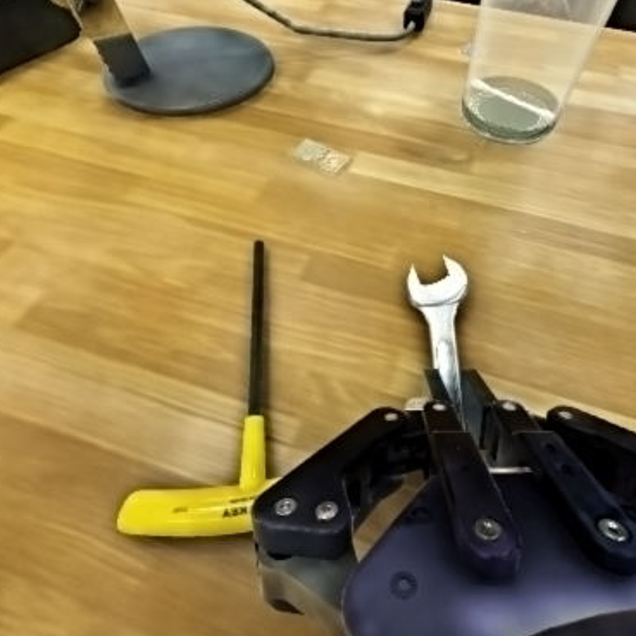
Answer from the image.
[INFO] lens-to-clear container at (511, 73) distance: 21.6 centimetres
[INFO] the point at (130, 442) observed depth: 18.3 centimetres
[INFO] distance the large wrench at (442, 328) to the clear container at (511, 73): 19.4 centimetres
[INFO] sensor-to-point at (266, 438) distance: 17.0 centimetres
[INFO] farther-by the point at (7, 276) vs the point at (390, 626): 20.6 centimetres
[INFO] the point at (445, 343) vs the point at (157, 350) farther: the point at (157, 350)
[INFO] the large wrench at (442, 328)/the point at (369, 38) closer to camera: the large wrench at (442, 328)
